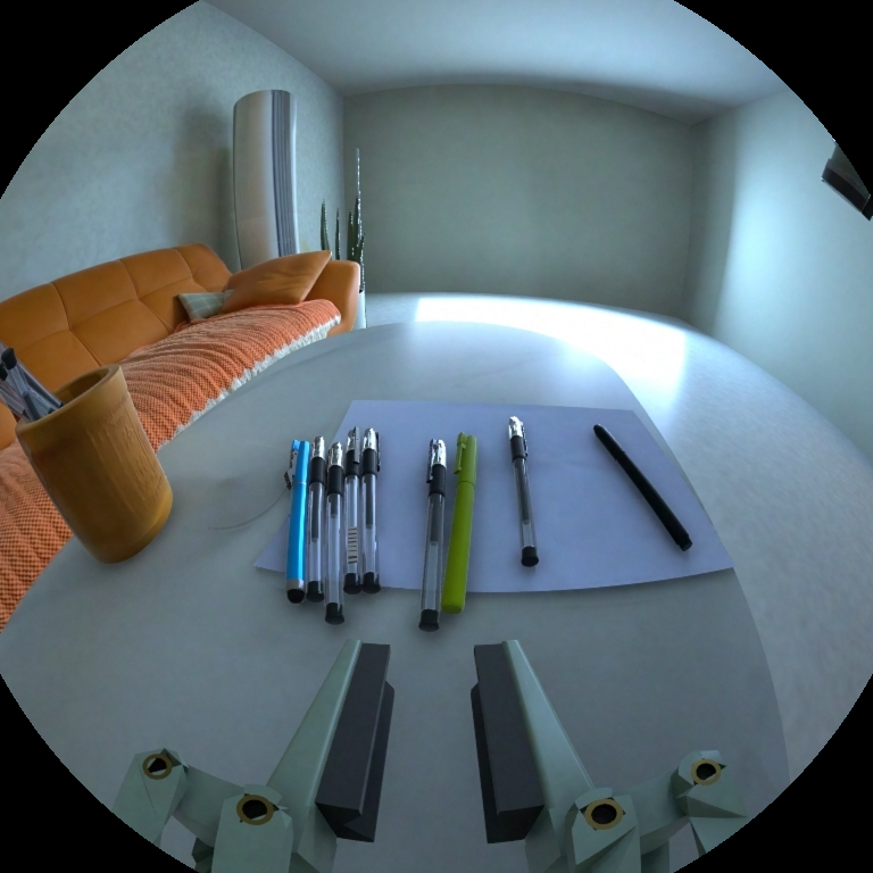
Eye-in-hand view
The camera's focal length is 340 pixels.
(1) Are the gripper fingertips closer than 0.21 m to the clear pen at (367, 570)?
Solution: yep
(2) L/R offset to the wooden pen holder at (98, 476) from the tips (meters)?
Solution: Estimate: 0.203 m left.
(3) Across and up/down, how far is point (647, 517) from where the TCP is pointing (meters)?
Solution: 0.142 m right and 0.002 m up.
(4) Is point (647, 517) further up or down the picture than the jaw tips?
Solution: Point (647, 517) is further up in the picture.
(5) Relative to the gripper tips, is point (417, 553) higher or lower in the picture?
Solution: Point (417, 553) is higher in the picture.
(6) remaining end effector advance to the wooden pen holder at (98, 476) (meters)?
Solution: 0.058 m.
